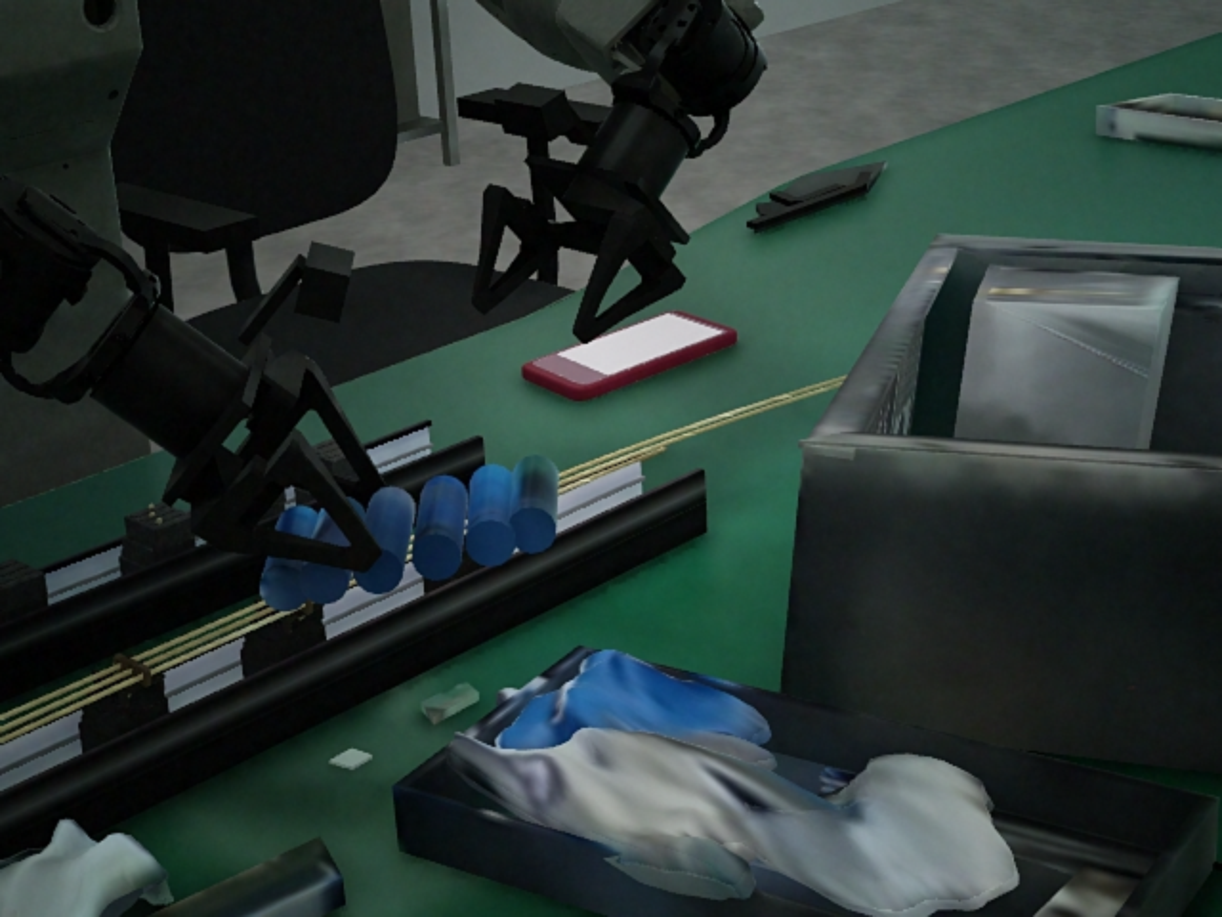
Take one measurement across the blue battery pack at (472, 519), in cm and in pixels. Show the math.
Real span ≈ 7.4 cm
Endpoints: (414, 533), (557, 501)
Span in the image = √((557 - 414)² + (533 - 501)²) = 147 px
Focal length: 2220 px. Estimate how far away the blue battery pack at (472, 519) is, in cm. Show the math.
Depth = focal length × real span / span in the image = 2220 × 7.4 / 147 = 111.8 cm
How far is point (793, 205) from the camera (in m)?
2.08
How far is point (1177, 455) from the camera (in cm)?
105.5
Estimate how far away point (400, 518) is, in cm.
113.2
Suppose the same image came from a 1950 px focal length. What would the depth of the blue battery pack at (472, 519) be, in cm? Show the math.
Depth = focal length × real span / span in the image = 1950 × 7.4 / 147 = 98.2 cm
